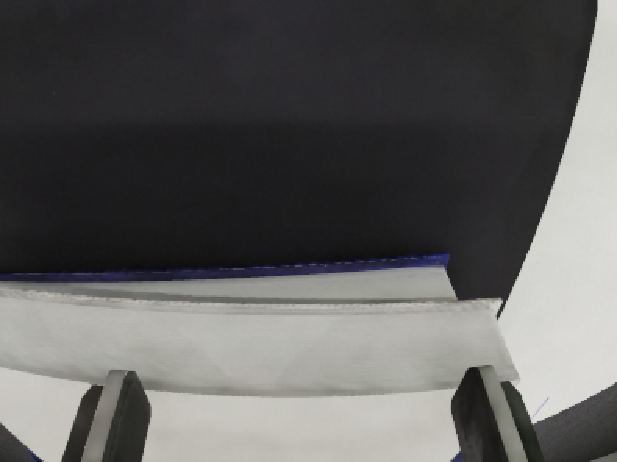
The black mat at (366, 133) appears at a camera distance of 0.157 meters.
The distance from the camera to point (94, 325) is 0.147 meters.
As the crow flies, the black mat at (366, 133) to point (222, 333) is 0.091 meters.
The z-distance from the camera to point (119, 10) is 0.121 meters.
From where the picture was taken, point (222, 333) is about 0.150 meters away.
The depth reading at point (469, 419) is 0.099 meters.
